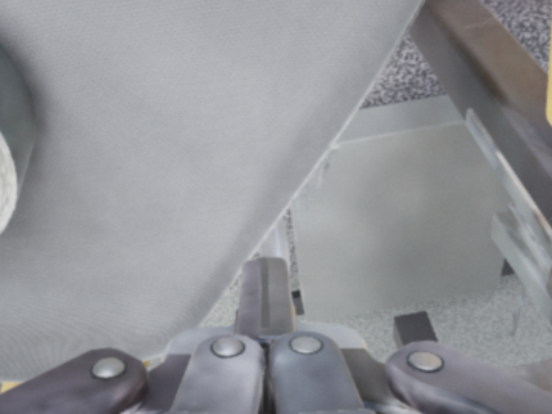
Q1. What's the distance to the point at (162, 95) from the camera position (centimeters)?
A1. Looks like 30.2 centimeters.

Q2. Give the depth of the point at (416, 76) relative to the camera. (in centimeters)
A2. It's roughly 120.9 centimeters from the lens.

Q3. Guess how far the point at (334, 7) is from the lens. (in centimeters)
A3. Somewhere near 27.6 centimeters.

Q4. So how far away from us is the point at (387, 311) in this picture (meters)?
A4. 1.685 meters.

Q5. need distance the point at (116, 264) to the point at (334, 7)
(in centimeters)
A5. Somewhere around 19.4 centimeters.

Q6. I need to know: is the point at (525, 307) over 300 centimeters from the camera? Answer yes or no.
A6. no

